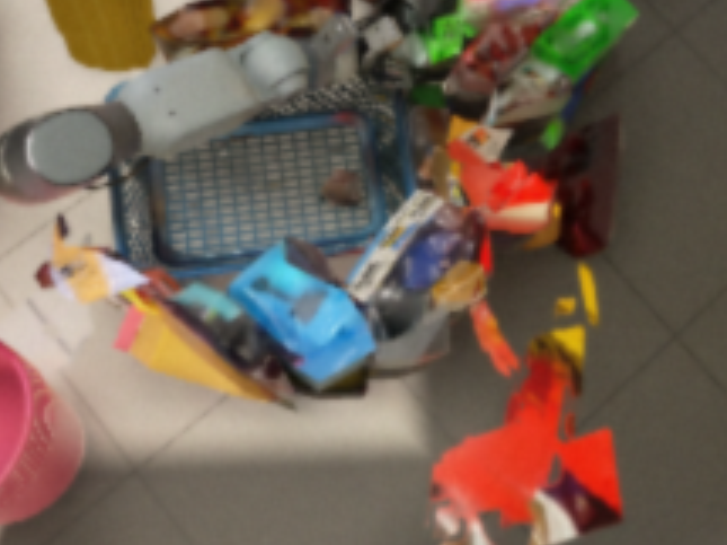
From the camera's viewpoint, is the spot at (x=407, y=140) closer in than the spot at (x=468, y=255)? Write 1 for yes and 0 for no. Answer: 0
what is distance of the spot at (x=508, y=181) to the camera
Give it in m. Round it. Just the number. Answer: 1.3
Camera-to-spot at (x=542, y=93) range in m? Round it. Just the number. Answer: 1.4
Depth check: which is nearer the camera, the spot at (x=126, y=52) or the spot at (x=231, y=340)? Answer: spot at (x=231, y=340)
